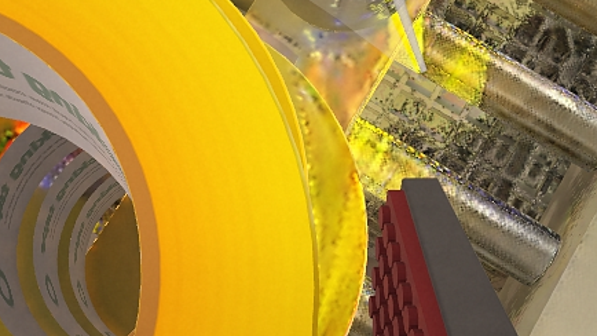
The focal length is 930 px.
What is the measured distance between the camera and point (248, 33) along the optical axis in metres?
0.185

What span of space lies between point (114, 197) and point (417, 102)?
22.41 inches

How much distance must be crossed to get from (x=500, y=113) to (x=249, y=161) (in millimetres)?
404

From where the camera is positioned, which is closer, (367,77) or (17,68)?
(17,68)

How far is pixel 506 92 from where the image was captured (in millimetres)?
501

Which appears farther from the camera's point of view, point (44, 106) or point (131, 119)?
point (44, 106)

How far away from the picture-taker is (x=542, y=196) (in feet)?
2.946

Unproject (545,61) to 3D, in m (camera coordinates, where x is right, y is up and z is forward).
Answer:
(0.240, 0.104, 0.929)

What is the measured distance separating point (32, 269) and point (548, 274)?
0.309 meters

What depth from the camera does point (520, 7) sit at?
938 mm

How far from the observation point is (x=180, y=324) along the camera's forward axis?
0.383 ft

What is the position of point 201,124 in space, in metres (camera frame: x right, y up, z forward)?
(-0.013, 0.006, 0.123)

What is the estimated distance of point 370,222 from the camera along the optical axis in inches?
40.57

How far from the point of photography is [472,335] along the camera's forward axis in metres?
0.098

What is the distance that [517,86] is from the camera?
0.500 metres

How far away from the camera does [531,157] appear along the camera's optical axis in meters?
0.904

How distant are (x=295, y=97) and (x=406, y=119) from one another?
707 mm

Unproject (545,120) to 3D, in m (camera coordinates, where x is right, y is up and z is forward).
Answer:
(0.129, 0.025, 0.500)

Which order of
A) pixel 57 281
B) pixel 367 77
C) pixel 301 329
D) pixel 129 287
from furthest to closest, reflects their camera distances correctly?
pixel 367 77, pixel 129 287, pixel 57 281, pixel 301 329

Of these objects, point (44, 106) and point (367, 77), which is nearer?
point (44, 106)

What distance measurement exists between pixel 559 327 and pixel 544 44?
1.682ft

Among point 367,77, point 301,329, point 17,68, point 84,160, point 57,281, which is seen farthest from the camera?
point 367,77
